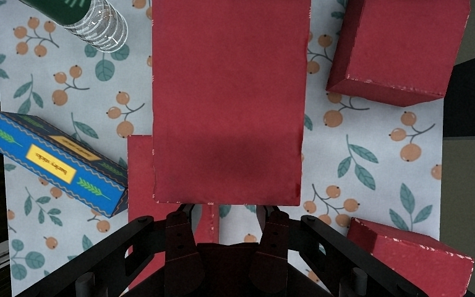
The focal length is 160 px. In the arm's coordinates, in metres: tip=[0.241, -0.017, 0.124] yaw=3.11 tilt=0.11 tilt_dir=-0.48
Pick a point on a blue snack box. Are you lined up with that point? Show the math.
Blue snack box: at (65, 158)
Where the gripper would land: (236, 179)
Error right in the picture ≈ -0.230 m
Error up in the picture ≈ 0.033 m
Picture right, in the arm's axes = (cos(yaw), sin(yaw)) = (cos(3.11), sin(3.11)) = (-1.000, 0.032)
Picture up, in the arm's axes = (-sin(yaw), cos(yaw)) = (-0.032, -1.000)
Move = error right · picture right + error up · picture up = -0.230 · (-1.000, 0.032) + 0.033 · (-0.032, -1.000) = (0.229, -0.040) m
New position = tip + move = (0.241, -0.017) + (0.229, -0.040) = (0.470, -0.057) m
Distance to move = √(0.229² + (-0.040)²) = 0.232 m
Lined up (within 0.02 m)? 0.232 ≥ 0.02, so no
